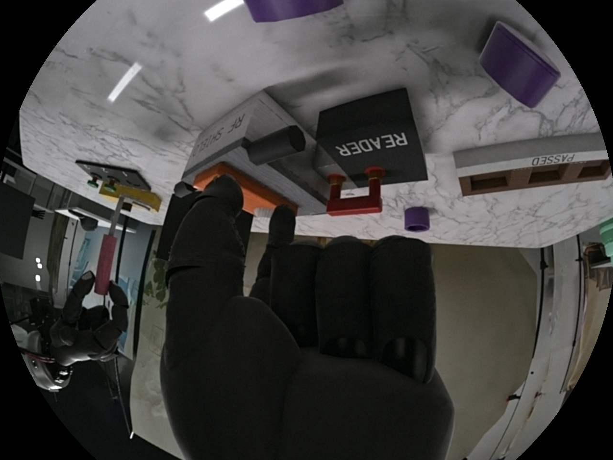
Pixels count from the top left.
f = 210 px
what is distance of pixel (197, 207) to the camera
Measure in centimeters. Roughly is fine. Number only. 7
pixel (275, 71) vs the flat black board at pixel (125, 173), which is further away flat black board at pixel (125, 173)
how far away is the wooden tray at pixel (521, 165) from the camera in this shot
Measure in centimeters. Roughly is fine. Number only. 12
Roughly how far is the flat black board at pixel (125, 173) from the cap at pixel (497, 79) in the actual scene? Measure in centimeters. Roughly is fine. Number only. 50
Range to the red u-shaped bar at pixel (372, 205)? Measure in centimeters. Roughly is fine. Number only. 17
In this image, which is closer: pixel (163, 235) or the cap at pixel (497, 79)? cap at pixel (497, 79)
